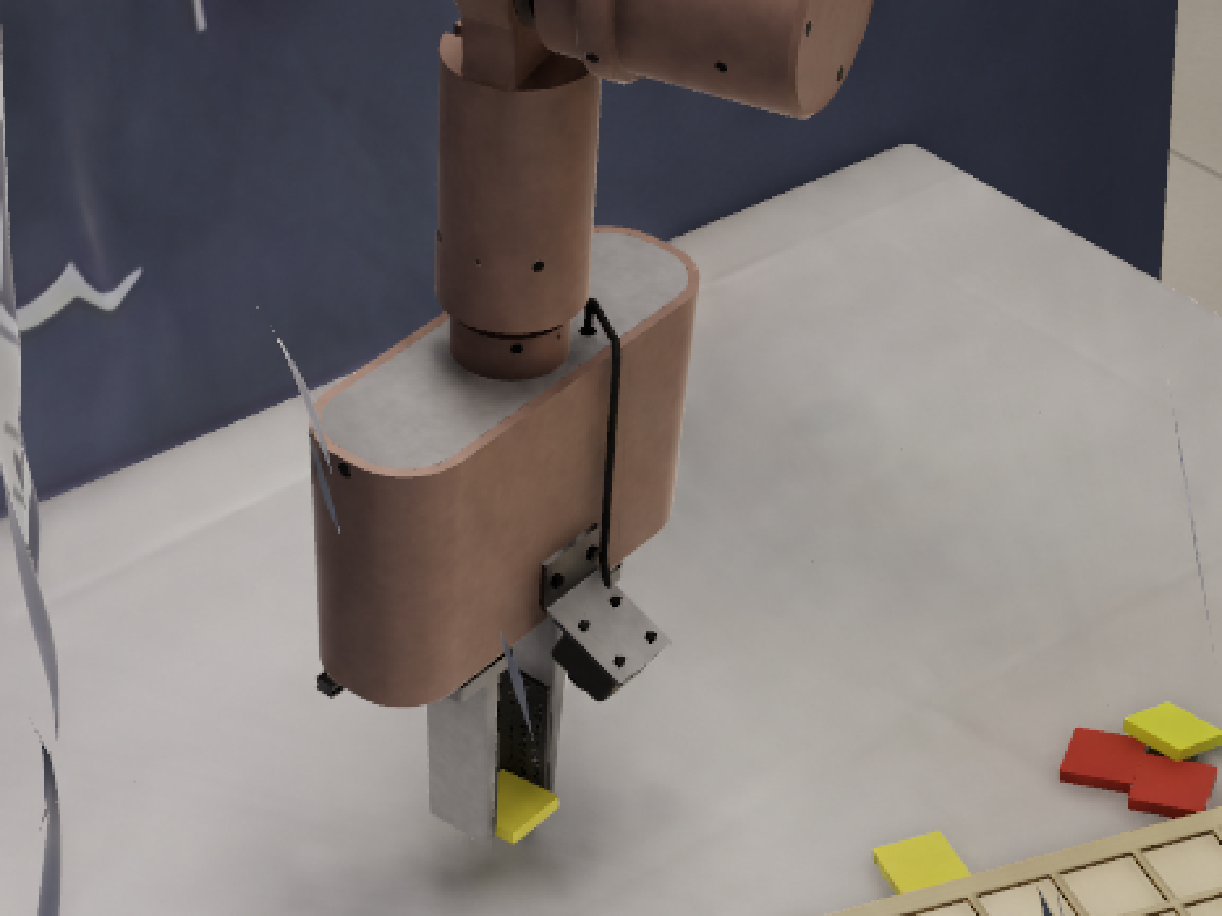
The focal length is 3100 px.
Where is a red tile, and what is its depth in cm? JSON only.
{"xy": [1160, 775], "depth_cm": 107.0}
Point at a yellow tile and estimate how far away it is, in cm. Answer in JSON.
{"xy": [516, 802], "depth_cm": 107.1}
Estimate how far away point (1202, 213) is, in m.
2.765
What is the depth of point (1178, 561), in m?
1.174
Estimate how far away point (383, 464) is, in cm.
90.9
